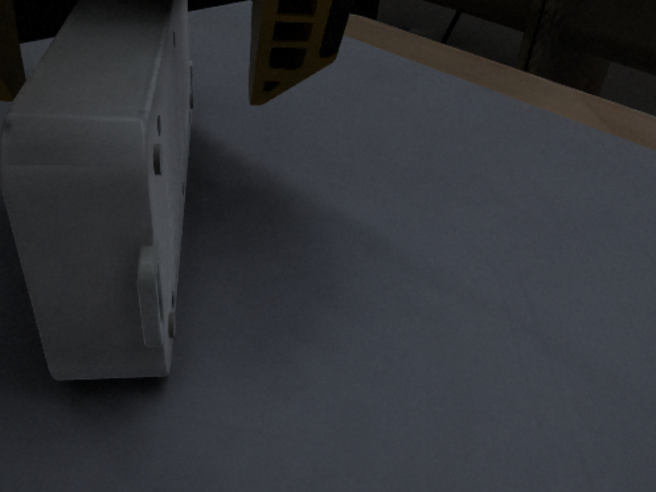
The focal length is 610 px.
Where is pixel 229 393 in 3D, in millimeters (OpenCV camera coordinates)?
(-25, 37, 155)

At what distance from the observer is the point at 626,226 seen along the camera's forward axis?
236 millimetres

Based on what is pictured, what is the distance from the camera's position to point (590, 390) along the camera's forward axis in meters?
0.167

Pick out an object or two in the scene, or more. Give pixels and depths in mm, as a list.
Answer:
- white power strip (91,229): 120 mm

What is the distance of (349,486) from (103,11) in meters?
0.139

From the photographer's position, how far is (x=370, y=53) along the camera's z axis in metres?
0.370

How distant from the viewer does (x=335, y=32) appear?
18.4 centimetres

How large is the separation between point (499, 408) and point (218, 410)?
0.071 metres

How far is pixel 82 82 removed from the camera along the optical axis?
0.128 meters

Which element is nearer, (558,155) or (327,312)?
(327,312)

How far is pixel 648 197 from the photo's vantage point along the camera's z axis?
256 millimetres

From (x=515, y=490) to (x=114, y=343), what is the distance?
9.7 cm

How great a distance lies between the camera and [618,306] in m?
0.197

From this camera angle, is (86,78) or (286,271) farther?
(286,271)

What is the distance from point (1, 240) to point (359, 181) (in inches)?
5.11

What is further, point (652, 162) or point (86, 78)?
point (652, 162)

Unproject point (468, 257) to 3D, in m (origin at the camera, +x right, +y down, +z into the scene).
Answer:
(0.048, 0.004, 0.211)

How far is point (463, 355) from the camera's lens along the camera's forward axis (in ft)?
0.568
